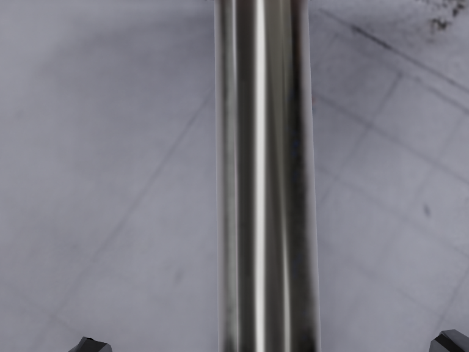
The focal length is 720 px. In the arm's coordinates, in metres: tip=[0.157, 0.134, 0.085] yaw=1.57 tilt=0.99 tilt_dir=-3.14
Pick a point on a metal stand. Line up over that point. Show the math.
Metal stand: at (248, 175)
Where the gripper would land: (267, 331)
Gap right in the image ~ -0.003 m
Gap up in the image ~ 0.028 m
Image right, in the arm's axes = (cos(yaw), sin(yaw)) = (cos(1.57), sin(1.57)) = (0.001, 1.000)
Image up, in the arm's axes = (-sin(yaw), cos(yaw)) = (-1.000, 0.001)
Move = gap right * image right + gap up * image up = -0.003 * (0.001, 1.000) + 0.028 * (-1.000, 0.001) = (-0.028, -0.003) m
Target = tip + move = (0.157, 0.134) + (-0.028, -0.003) = (0.129, 0.131) m
Length of the move = sqrt((-0.028)**2 + (-0.003)**2) = 0.028 m
Already lined up (within 0.02 m)? 0.028 >= 0.02, so no
